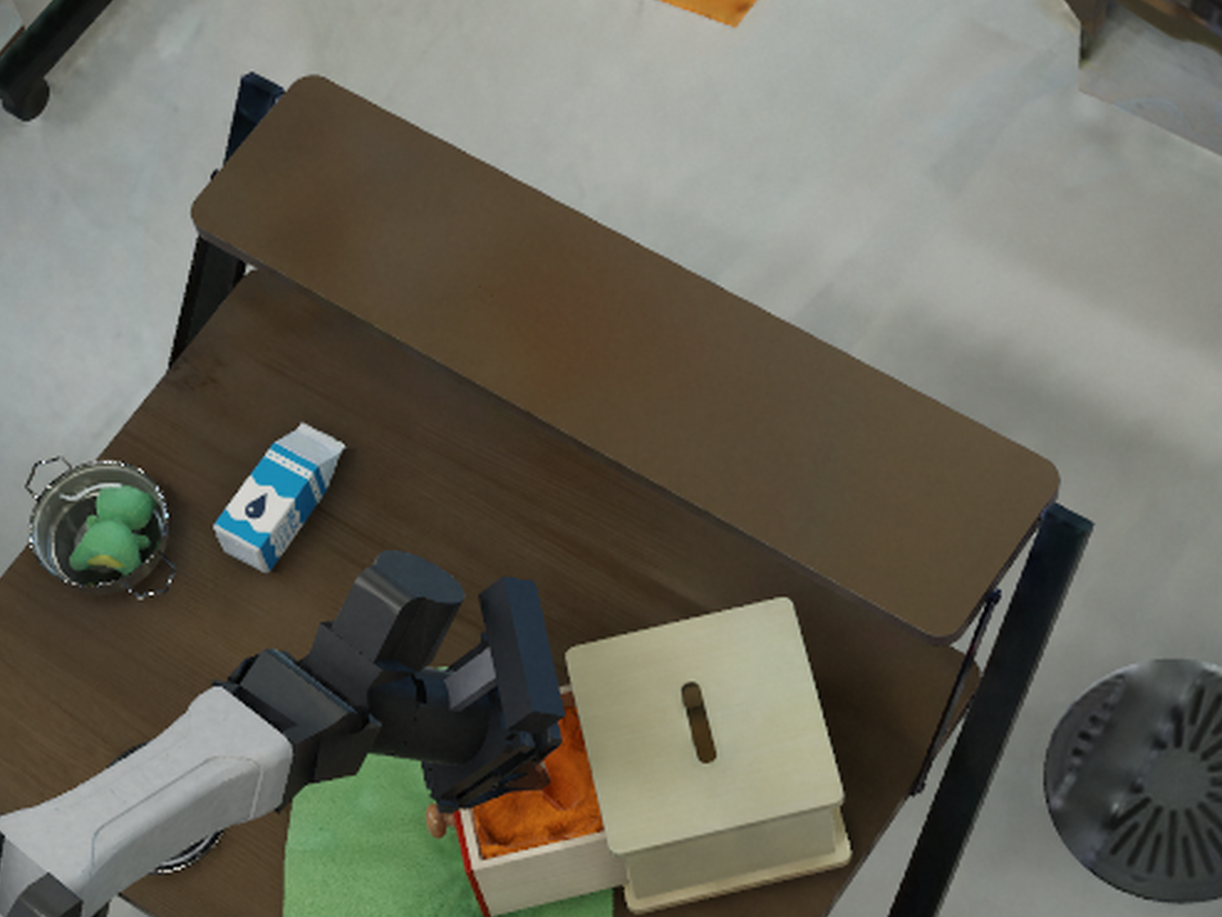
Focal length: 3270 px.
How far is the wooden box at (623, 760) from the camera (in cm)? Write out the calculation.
Real size ≈ 18.2 cm
Edges: (595, 642), (659, 908)
Size in the image = √((659 - 595)² + (908 - 642)²) = 274 px
Depth = focal length × real size / size in the image = 3270 × 18.2 / 274 = 217.2 cm
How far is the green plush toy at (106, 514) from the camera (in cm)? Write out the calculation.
Real size ≈ 6.0 cm
Edges: (104, 564), (108, 483)
Size in the image = √((108 - 104)² + (564 - 483)²) = 81 px
Depth = focal length × real size / size in the image = 3270 × 6.0 / 81 = 242.2 cm
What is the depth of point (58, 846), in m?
1.748
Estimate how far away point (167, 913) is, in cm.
219.2
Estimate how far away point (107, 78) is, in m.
3.388
